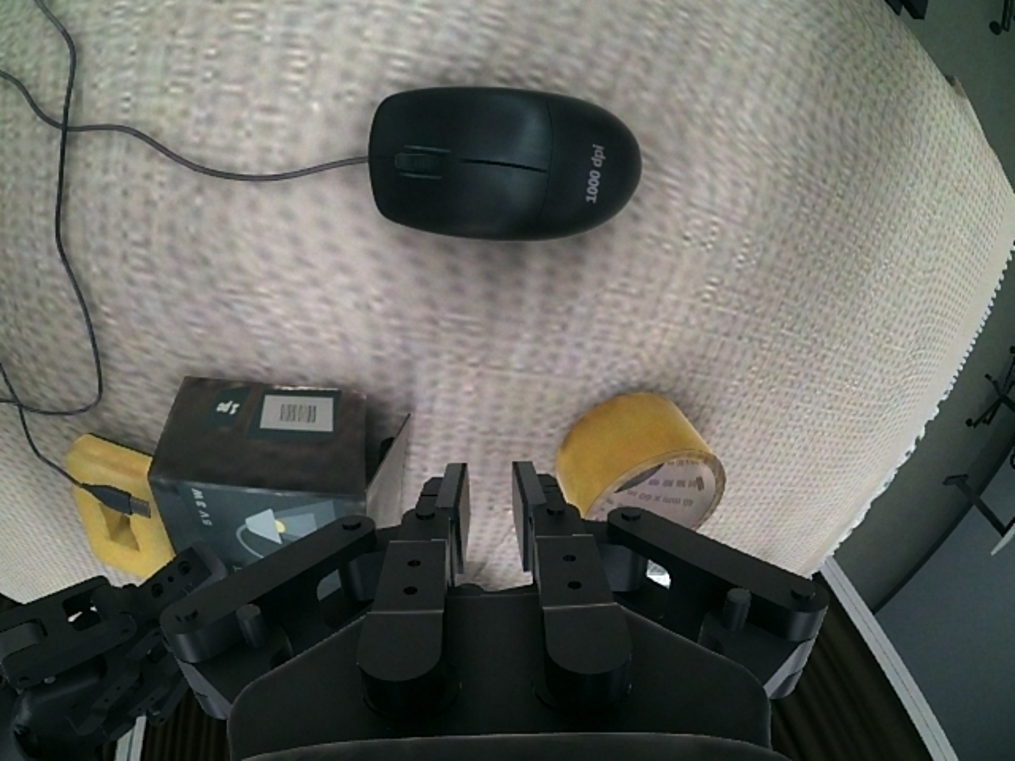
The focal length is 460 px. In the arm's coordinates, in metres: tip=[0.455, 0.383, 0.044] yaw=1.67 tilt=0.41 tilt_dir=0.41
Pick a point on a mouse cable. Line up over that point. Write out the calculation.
Mouse cable: pixel (61, 178)
Going straight down, the gripper lands at: (462, 358)
Offset right in the picture ≈ -0.191 m
Offset up in the picture ≈ 0.125 m
Picture right, in the arm's axes = (cos(yaw), sin(yaw)) = (cos(1.67), sin(1.67)) = (-0.099, 0.995)
Picture up, in the arm's axes = (-sin(yaw), cos(yaw)) = (-0.995, -0.099)
Move = offset right × picture right + offset up × picture up = -0.191 × (-0.099, 0.995) + 0.125 × (-0.995, -0.099) = (-0.105, -0.202) m
Goal = tip + move = (0.455, 0.383) + (-0.105, -0.202) = (0.350, 0.181) m
Distance to move = √((-0.105)² + (-0.202)²) = 0.228 m
Lined up before the move (within 0.02 m)? 0.228 ≥ 0.02, so no
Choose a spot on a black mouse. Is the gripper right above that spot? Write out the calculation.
Black mouse: pixel (522, 138)
Going straight down, the gripper lands at: (462, 358)
Offset right in the picture ≈ 0.021 m
Offset up in the picture ≈ 0.106 m
Picture right, in the arm's axes = (cos(yaw), sin(yaw)) = (cos(1.67), sin(1.67)) = (-0.099, 0.995)
Picture up, in the arm's axes = (-sin(yaw), cos(yaw)) = (-0.995, -0.099)
Move = offset right × picture right + offset up × picture up = 0.021 × (-0.099, 0.995) + 0.106 × (-0.995, -0.099) = (-0.108, 0.010) m
Goal = tip + move = (0.455, 0.383) + (-0.108, 0.010) = (0.347, 0.393) m
Distance to move = √((-0.108)² + 0.010²) = 0.108 m
Lined up (within 0.02 m)? 0.108 ≥ 0.02, so no
